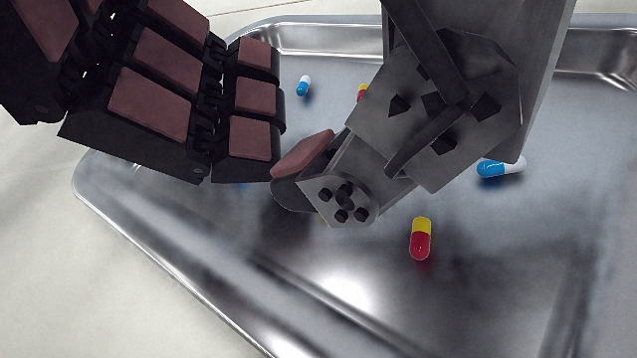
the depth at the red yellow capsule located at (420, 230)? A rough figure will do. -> around 5in
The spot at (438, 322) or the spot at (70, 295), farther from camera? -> the spot at (70, 295)
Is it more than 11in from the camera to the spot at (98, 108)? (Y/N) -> N
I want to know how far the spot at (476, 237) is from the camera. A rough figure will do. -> around 5in
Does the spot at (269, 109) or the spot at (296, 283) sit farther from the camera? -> the spot at (269, 109)
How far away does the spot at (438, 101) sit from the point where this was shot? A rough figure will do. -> around 2in
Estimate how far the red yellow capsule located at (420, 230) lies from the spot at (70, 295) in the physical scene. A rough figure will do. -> around 7in
